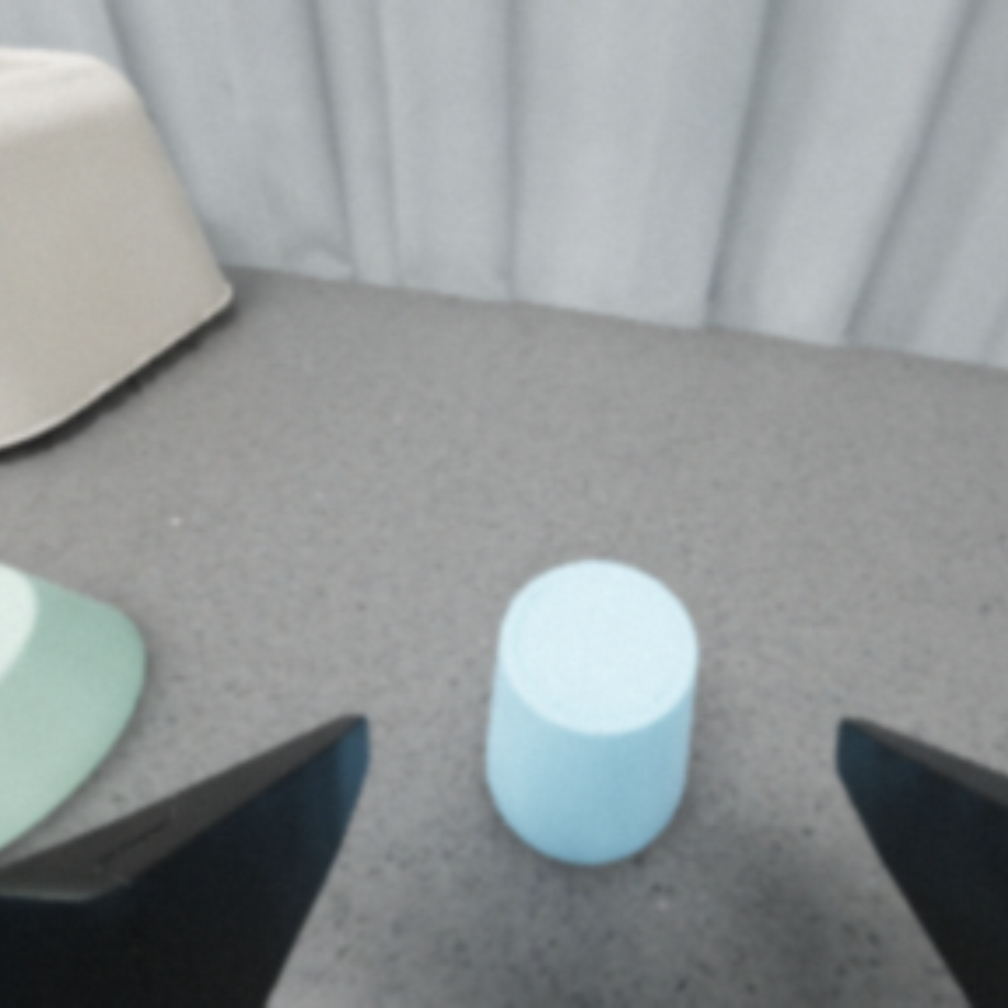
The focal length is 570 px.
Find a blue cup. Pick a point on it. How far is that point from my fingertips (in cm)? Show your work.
Where the fingertips would meet: at (604, 747), depth ≈ 10.5 cm
Blue cup: at (575, 656), depth ≈ 15.7 cm
Forward = object depth − fingertip depth = 15.7 − 10.5 = 5.2 cm
Right of the fingertips ≈ -0.5 cm
Down from the fingertips ≈ -0.3 cm
Total distance = √(forward² + right² + down²) = √(5.2² + (-0.5)² + (-0.3)²) = 5.2 cm
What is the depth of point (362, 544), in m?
0.29
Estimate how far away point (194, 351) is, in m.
0.41
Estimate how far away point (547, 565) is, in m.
0.28
